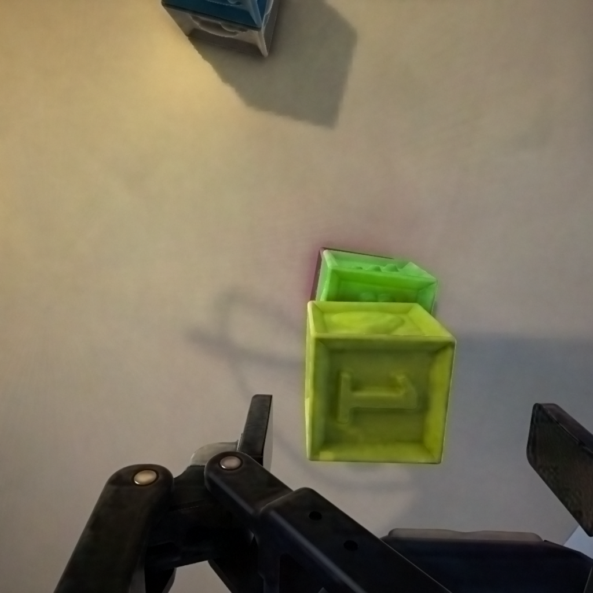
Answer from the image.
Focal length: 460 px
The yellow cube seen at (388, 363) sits 177mm from the camera.
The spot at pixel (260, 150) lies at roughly 310mm from the camera.
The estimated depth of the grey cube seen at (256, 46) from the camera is 289mm.
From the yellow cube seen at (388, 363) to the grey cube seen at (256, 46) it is 223mm.
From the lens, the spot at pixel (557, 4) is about 289mm away.
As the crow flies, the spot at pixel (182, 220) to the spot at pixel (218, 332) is 85mm.
